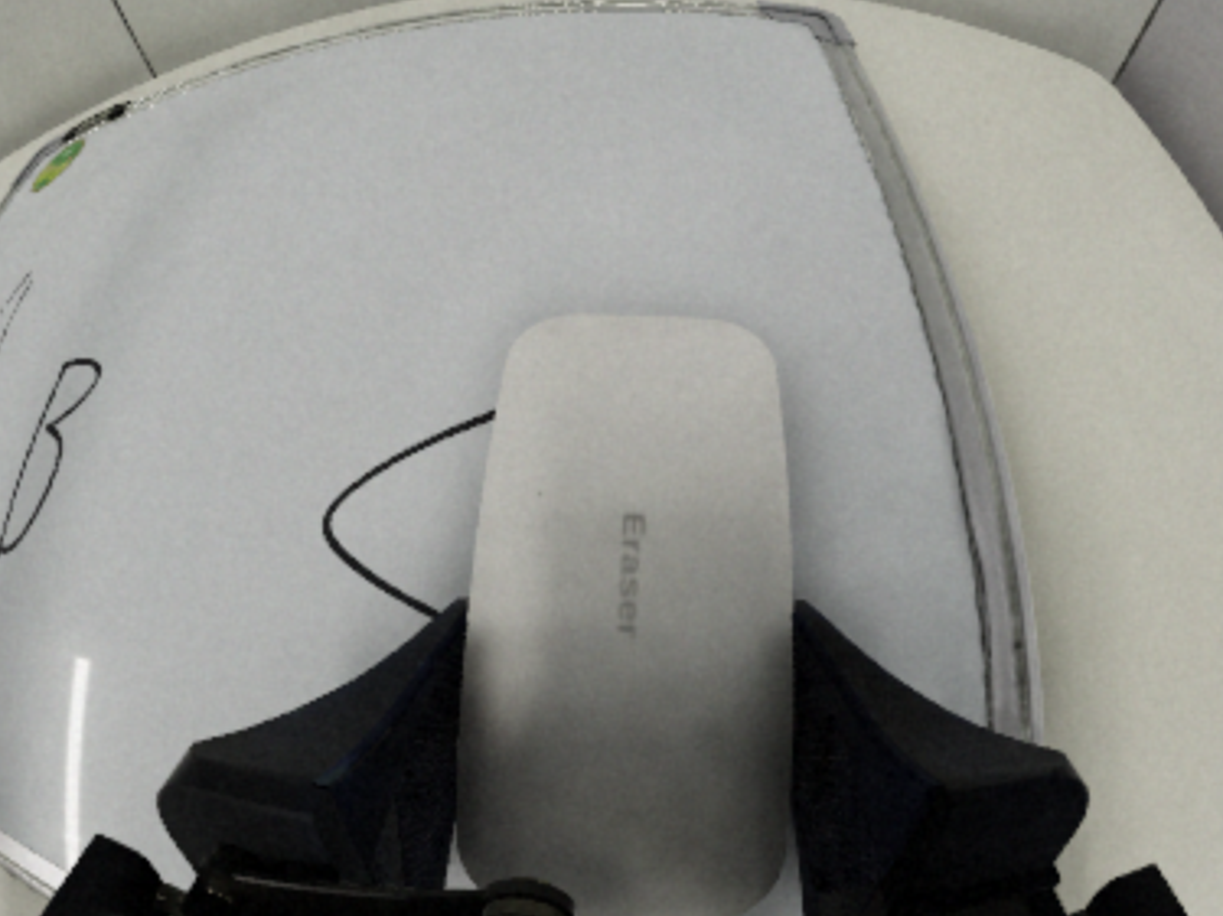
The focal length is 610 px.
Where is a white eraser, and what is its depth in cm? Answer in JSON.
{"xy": [683, 709], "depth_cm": 10.0}
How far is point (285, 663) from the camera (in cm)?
13.3
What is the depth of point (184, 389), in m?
0.16
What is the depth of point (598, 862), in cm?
9.4
